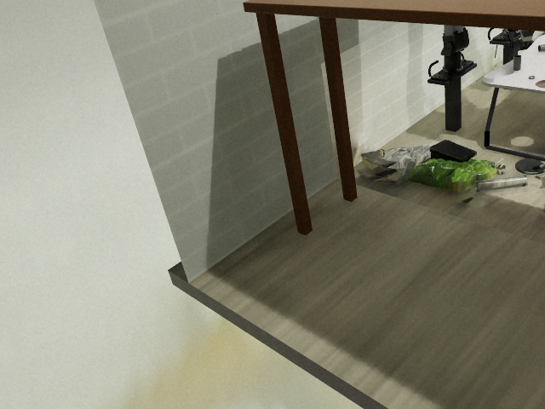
The spot at <454, 91> appears at a camera distance of 2.12m.
The green plastic bag located at <473, 169> and the grey pipe located at <497, 181> are 0.11m apart.
The straight-line distance between the spot at <525, 164> and the spot at <433, 187> is 0.33m.
